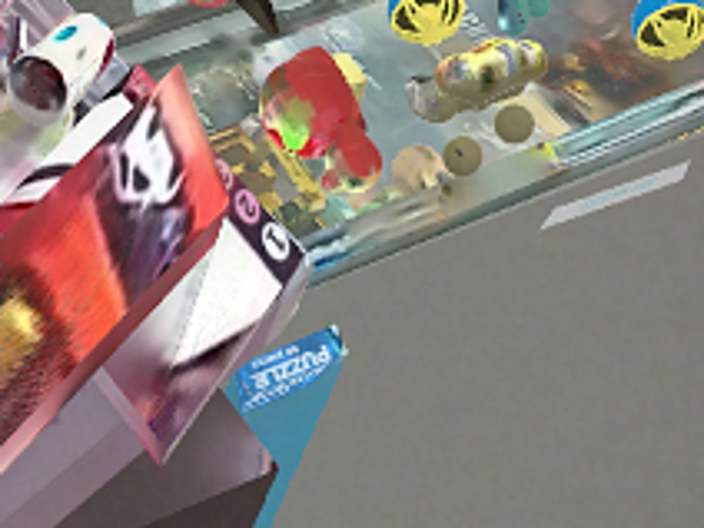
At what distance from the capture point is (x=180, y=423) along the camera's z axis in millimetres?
1748

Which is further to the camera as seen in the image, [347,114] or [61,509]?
[347,114]

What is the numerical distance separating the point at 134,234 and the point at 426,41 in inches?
18.77

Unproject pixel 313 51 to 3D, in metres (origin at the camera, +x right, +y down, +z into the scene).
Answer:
(-0.030, -0.166, 2.058)

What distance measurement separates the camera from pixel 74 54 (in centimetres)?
190.4

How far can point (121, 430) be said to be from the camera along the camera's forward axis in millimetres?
1765

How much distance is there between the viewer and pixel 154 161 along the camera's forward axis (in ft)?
6.01

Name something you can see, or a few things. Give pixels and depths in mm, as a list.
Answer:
- flat box [177, 363]: 1780 mm
- red turtle toy [303, 88]: 2027 mm

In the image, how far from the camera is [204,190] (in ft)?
5.99

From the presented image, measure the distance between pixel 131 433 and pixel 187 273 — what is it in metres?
0.12

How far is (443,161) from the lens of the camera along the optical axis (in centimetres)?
211.6

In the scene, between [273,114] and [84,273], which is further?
[273,114]

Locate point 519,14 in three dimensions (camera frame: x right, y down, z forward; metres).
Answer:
(0.140, -0.209, 2.234)

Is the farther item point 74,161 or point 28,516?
point 74,161

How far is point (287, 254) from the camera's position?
6.142 ft

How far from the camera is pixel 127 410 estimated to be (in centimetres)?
175.2

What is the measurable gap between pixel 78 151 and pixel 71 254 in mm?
145

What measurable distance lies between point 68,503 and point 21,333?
0.14 metres
